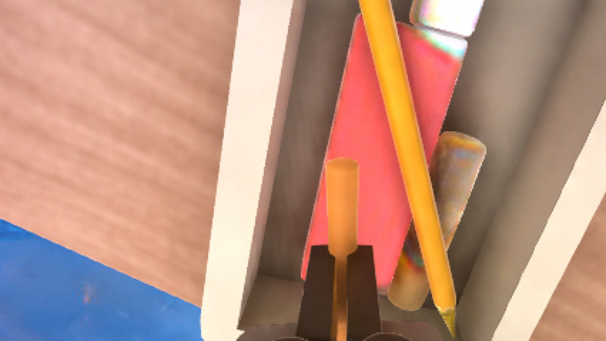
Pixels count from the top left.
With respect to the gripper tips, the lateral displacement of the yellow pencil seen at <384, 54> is 0.5 inches right.
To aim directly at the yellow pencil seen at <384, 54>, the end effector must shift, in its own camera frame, up.
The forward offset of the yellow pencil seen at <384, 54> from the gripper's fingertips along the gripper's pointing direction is 1.1 inches.
